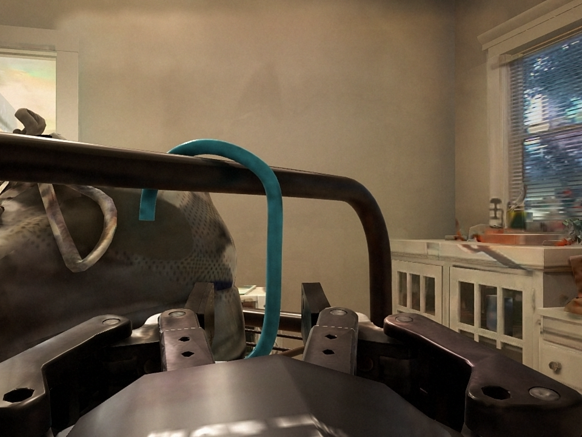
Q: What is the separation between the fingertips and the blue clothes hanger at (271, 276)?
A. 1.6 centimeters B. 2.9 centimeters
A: A
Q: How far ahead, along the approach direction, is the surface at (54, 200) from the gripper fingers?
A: 0.6 centimeters
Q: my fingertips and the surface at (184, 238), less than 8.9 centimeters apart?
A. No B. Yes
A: B
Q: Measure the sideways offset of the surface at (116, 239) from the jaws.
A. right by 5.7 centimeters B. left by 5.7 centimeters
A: B
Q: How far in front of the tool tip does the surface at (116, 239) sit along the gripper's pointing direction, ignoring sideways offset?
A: 0.8 centimeters
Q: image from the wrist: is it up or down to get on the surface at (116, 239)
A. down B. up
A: B
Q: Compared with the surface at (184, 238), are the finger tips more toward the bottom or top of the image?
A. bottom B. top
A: A
